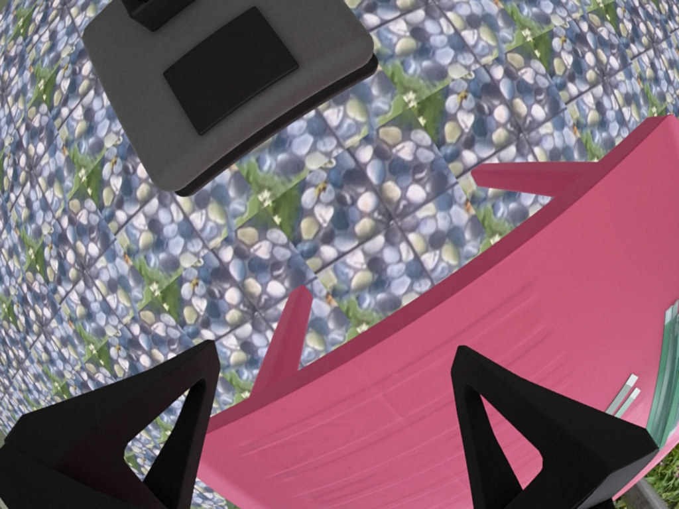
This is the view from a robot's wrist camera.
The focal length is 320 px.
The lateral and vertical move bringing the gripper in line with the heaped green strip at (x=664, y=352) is 39 centimetres right and 12 centimetres down.
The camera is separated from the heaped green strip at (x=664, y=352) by 23 centimetres.
